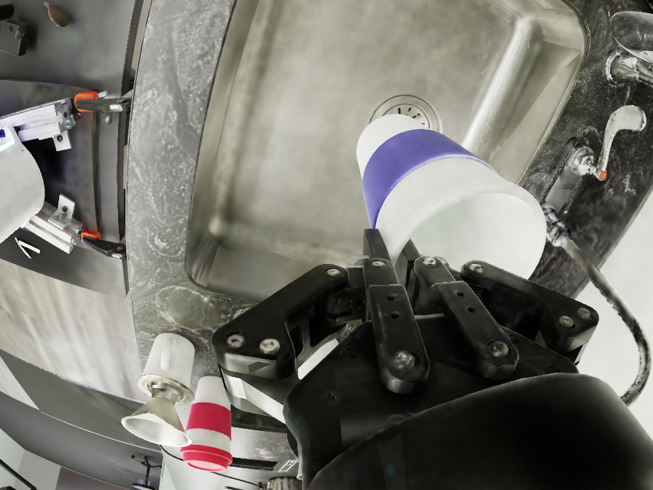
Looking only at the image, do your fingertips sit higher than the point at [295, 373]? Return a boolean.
True.
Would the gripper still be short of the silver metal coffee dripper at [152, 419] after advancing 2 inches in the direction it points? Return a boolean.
true
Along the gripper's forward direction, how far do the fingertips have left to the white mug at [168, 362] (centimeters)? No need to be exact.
Close to 17 centimeters.
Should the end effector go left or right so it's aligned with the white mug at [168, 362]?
For the white mug at [168, 362], it's left.
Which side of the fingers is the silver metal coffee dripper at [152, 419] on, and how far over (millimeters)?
I'd say 266 millimeters left.
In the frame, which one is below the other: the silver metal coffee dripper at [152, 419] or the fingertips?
In the frame, the silver metal coffee dripper at [152, 419] is below the fingertips.
